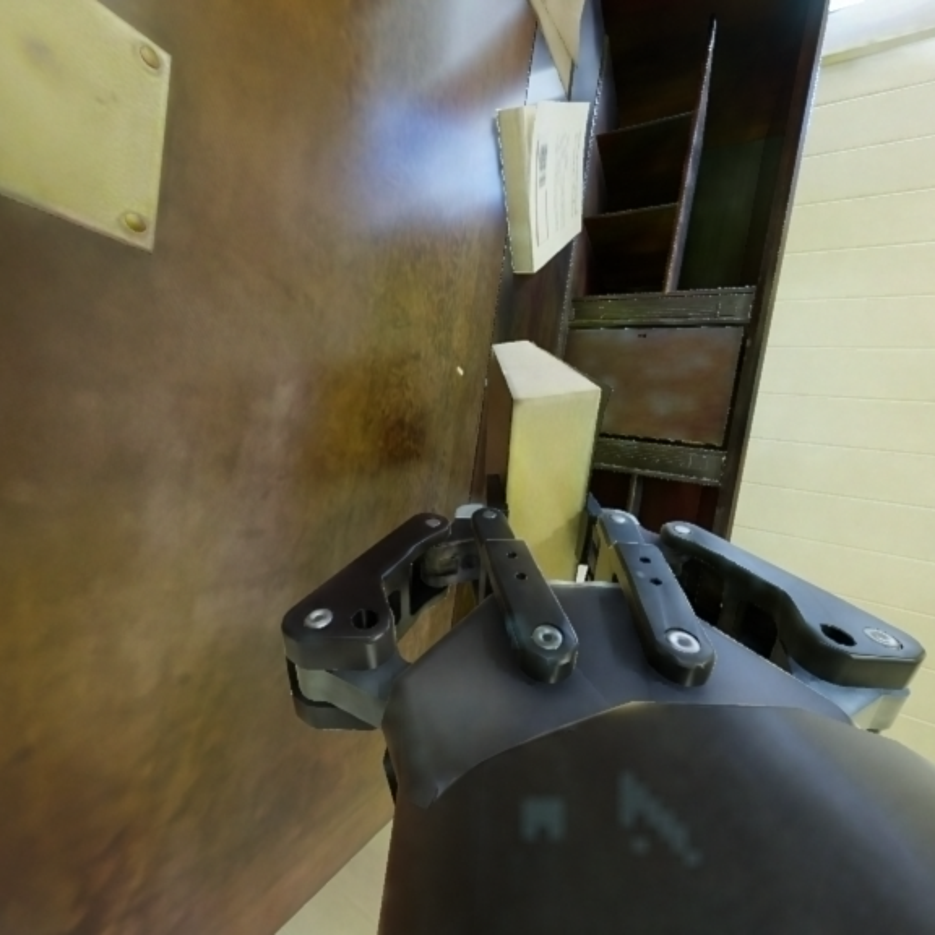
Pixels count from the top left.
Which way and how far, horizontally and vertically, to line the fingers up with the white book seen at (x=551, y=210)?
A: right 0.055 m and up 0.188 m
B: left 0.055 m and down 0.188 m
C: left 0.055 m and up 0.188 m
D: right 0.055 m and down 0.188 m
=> A: right 0.055 m and up 0.188 m
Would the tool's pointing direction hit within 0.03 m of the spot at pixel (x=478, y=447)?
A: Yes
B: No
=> B: No
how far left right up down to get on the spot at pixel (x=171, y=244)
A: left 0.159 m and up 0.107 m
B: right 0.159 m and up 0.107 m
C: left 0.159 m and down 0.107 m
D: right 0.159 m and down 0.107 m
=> A: left 0.159 m and up 0.107 m
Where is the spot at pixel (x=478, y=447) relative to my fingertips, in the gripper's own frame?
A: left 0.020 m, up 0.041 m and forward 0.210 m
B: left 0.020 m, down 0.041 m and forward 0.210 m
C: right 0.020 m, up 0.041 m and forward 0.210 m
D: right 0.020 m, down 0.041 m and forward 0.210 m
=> B: left 0.020 m, down 0.041 m and forward 0.210 m
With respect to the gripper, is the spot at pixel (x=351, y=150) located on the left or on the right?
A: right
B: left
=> B: left
